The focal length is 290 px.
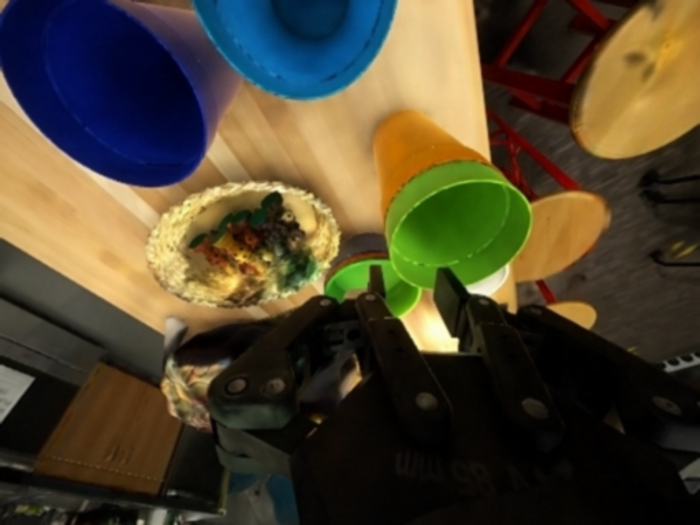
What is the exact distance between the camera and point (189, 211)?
335 mm

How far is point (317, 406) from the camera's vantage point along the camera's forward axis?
463 mm

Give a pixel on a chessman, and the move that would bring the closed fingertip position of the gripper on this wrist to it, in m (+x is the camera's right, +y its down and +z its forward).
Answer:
[271,198], offset (-0.123, -0.083, 0.164)

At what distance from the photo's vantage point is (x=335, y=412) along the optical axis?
0.07 m

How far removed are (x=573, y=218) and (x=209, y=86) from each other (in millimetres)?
944

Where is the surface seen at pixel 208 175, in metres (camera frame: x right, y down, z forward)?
(-0.160, -0.098, 0.325)

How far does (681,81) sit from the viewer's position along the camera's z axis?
0.57 meters

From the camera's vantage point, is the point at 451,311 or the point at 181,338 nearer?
the point at 451,311

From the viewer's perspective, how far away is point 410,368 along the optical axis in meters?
0.08

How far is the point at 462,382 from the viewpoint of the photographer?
81mm

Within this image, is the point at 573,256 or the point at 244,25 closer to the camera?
the point at 244,25

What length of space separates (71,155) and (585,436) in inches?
9.82

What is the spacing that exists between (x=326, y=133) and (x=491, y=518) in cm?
31.8

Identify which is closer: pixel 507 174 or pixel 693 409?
pixel 693 409

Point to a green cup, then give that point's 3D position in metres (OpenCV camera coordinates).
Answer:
(479, 230), at (0.101, -0.025, 0.223)

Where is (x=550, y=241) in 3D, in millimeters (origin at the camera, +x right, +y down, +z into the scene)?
(591, -63, 846)

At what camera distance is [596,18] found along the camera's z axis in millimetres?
820

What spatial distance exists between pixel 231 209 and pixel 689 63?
0.88 m

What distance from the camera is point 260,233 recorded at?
34.8cm
